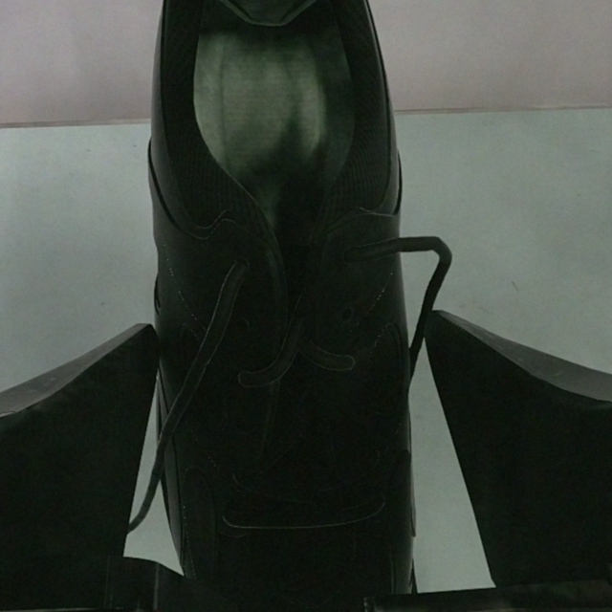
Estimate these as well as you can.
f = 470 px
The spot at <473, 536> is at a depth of 27 centimetres.
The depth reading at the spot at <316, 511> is 14 centimetres.
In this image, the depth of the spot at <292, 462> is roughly 15 centimetres.
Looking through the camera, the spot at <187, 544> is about 16 centimetres away.
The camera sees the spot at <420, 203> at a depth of 43 centimetres.
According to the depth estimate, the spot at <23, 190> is 41 centimetres from the camera.
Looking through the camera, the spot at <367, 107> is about 13 centimetres away.
